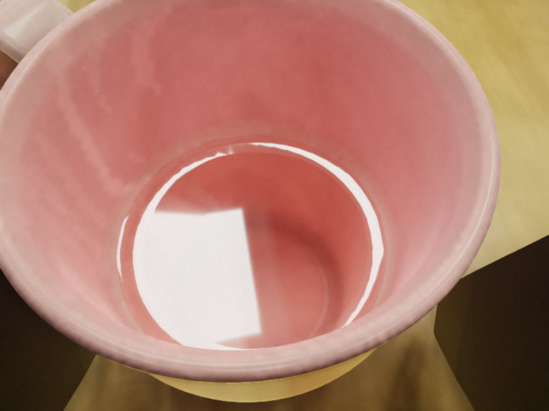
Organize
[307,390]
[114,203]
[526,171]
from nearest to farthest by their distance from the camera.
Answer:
[307,390] → [114,203] → [526,171]

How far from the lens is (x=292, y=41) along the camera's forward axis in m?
0.081

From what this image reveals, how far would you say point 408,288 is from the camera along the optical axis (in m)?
0.049

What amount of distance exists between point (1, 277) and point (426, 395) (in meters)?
0.087

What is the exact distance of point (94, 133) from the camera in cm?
7.7

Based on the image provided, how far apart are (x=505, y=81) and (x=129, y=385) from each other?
0.464 feet

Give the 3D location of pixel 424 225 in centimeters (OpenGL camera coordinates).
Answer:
(2.2, -0.3, -6.9)

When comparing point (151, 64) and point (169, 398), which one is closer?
point (151, 64)

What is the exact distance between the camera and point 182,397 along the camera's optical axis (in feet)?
0.342

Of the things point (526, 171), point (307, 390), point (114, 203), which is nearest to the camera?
point (307, 390)

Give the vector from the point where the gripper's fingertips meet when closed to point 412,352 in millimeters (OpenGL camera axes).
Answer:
(33, -11, -4)

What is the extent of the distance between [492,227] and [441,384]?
0.147ft

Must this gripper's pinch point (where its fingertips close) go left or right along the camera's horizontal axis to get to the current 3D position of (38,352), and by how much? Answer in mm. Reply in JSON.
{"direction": "left", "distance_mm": 38}

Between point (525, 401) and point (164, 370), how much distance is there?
5.6cm

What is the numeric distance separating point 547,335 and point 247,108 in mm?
65

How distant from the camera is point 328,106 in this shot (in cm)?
9.0

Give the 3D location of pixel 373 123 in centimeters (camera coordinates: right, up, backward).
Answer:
(1.7, 1.5, -8.4)

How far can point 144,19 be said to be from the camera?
0.073m

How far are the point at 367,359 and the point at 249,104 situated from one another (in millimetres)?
63

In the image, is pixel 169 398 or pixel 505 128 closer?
pixel 169 398

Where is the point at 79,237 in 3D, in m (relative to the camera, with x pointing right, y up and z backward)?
(-0.030, -0.005, -0.073)

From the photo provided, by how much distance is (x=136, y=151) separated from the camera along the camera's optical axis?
8.9cm

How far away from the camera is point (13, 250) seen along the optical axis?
1.92 inches

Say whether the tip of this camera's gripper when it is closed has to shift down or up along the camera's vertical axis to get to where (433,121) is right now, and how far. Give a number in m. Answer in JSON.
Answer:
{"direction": "up", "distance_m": 0.035}

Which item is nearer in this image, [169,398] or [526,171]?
[169,398]

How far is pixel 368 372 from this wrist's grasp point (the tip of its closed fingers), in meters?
0.027

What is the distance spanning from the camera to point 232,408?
103 millimetres
